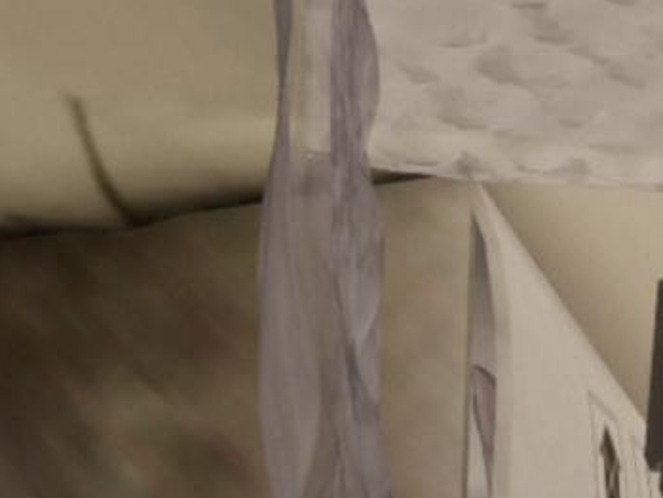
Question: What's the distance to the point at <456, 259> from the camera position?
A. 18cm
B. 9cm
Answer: A. 18cm

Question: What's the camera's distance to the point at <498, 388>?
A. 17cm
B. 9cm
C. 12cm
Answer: A. 17cm

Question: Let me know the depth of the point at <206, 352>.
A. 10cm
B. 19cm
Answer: B. 19cm

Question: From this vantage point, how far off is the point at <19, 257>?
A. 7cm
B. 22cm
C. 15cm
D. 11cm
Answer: B. 22cm

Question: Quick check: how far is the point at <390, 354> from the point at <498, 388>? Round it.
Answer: 2cm.

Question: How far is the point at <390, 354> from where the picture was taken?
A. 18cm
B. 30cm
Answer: A. 18cm

